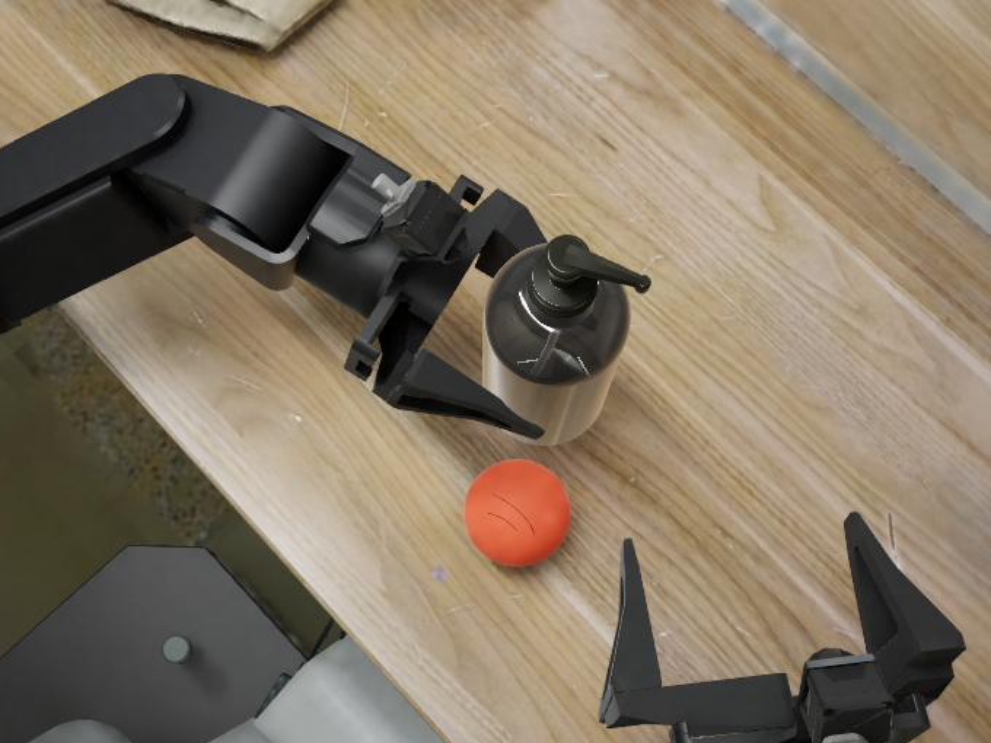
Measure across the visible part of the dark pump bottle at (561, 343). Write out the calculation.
Actual size ≈ 6.5 cm
Edge pixels: (482, 312), (617, 366)
Apparent size = √((617 - 482)² + (366 - 312)²) = 145 px
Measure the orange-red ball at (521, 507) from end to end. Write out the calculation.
Actual size ≈ 6.1 cm
Edge pixels: (478, 550), (554, 475)
Apparent size = √((554 - 478)² + (550 - 475)²) = 107 px
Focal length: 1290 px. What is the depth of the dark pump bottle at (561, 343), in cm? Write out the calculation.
Distance = focal length × actual size / apparent size = 1290 × 6.5 / 145 = 57.8 cm
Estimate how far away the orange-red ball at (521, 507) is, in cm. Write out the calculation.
Distance = focal length × actual size / apparent size = 1290 × 6.1 / 107 = 73.5 cm
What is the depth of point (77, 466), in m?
1.678
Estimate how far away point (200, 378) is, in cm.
79.8
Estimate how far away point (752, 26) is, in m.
0.852
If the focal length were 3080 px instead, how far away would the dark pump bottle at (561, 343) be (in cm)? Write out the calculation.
Distance = focal length × actual size / apparent size = 3080 × 6.5 / 145 = 138.1 cm
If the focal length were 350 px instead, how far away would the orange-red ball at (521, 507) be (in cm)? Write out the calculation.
Distance = focal length × actual size / apparent size = 350 × 6.1 / 107 = 20.0 cm
